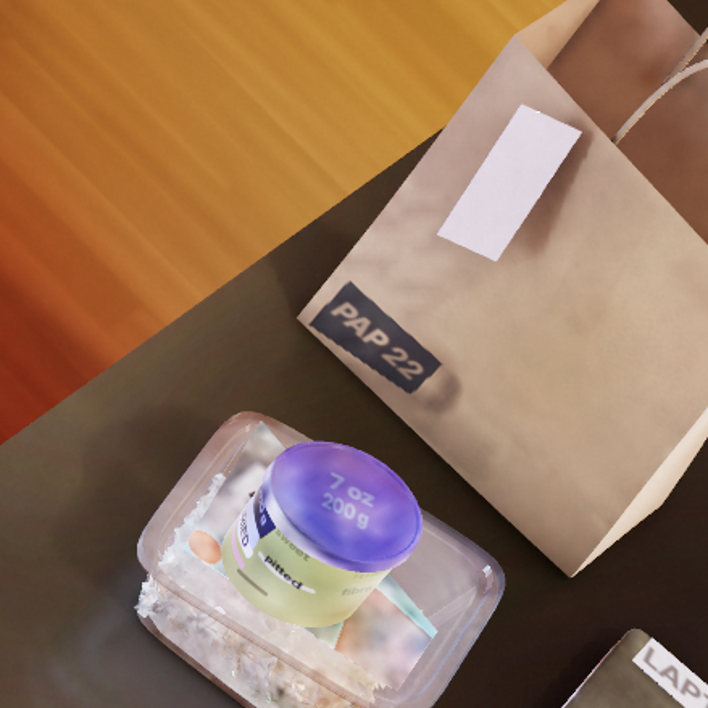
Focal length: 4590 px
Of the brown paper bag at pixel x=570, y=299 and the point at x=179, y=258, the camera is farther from the point at x=179, y=258.
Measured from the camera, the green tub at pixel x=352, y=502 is 2.4 meters away.
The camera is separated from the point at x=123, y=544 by 2.5 meters.
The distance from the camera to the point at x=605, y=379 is 2.6 meters.
